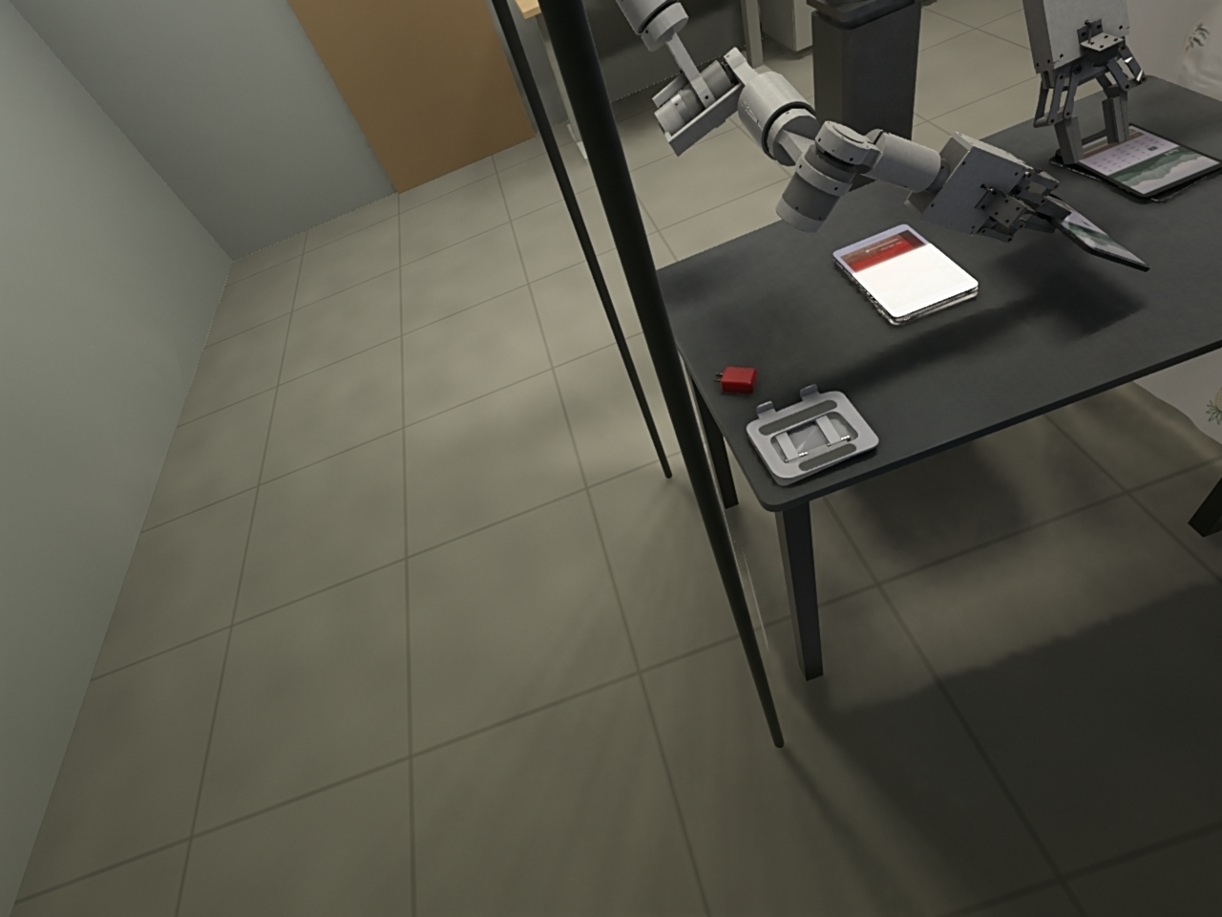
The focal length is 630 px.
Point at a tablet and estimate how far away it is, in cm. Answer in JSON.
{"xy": [1087, 229], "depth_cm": 83.3}
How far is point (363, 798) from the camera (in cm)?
150.6
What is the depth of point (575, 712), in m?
1.490
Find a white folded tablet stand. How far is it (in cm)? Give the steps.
Location: (786, 444)
Edges: (758, 451), (856, 409)
Size in the image = √((856 − 758)² + (451 − 409)²) = 107 px
True size ≈ 14.4 cm
Distance from the camera = focal length × true size / size in the image = 630 × 14.4 / 107 = 84.8 cm
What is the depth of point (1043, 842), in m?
1.107
